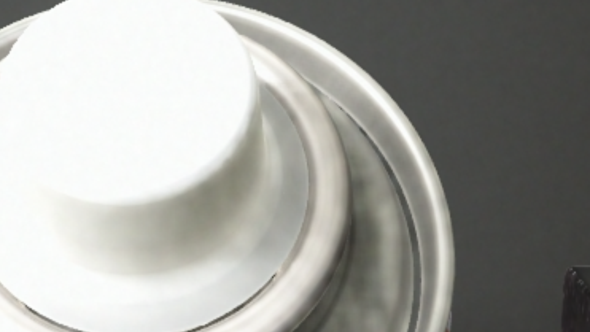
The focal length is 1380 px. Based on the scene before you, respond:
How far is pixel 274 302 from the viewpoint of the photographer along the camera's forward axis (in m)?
0.10

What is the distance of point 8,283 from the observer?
0.10 meters

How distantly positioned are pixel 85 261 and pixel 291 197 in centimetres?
1.7

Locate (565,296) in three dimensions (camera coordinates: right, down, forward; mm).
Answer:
(23, 11, 120)

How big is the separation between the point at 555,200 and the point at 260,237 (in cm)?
18.9

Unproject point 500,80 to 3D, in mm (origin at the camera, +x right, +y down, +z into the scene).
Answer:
(43, -18, 294)

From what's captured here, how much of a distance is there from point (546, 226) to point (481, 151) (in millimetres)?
21

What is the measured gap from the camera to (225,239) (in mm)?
97

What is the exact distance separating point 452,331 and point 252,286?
0.17 meters

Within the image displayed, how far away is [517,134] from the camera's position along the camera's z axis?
0.943ft

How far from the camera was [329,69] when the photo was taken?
12.2 cm

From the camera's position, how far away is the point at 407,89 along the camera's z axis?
11.50 inches

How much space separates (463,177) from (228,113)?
19.5 cm

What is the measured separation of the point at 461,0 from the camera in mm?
305

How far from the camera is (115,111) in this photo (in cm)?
9.1

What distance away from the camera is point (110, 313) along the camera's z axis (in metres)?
0.10

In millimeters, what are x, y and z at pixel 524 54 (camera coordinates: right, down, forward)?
(49, -24, 298)
